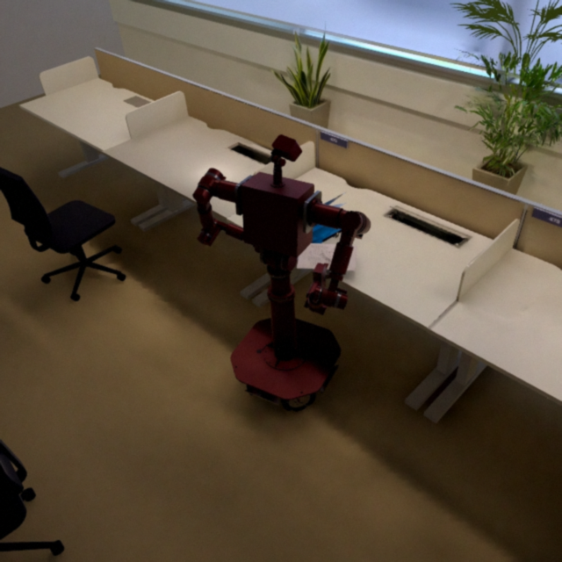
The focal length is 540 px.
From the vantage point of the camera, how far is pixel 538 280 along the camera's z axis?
2.69 m

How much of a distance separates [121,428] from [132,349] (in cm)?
60.7

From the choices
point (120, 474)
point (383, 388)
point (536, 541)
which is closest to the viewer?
point (536, 541)

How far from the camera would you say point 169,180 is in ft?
11.94

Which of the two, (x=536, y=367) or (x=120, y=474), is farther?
(x=120, y=474)

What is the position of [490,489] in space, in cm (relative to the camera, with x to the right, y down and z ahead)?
(102.6, 102.2, 266.3)

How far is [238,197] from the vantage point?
247.6cm

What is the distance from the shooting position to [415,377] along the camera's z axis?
10.533 ft

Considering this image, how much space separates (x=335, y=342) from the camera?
10.318ft

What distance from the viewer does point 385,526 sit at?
2.55 meters

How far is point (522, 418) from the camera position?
116.44 inches

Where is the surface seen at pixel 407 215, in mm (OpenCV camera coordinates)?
(748, -389, 3229)

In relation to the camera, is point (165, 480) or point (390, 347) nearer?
point (165, 480)

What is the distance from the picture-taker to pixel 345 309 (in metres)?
3.68

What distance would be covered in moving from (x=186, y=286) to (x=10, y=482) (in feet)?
6.63

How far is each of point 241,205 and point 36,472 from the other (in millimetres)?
1788

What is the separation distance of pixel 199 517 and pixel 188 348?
1.13 meters
